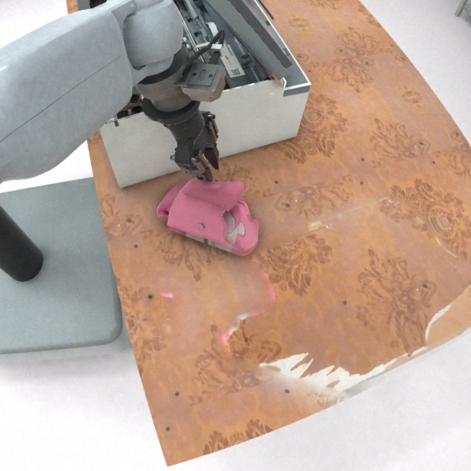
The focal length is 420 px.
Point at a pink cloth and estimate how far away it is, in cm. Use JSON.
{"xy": [220, 225], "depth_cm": 69.9}
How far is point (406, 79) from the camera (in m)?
0.936
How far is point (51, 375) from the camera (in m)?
1.316
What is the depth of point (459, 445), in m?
1.181
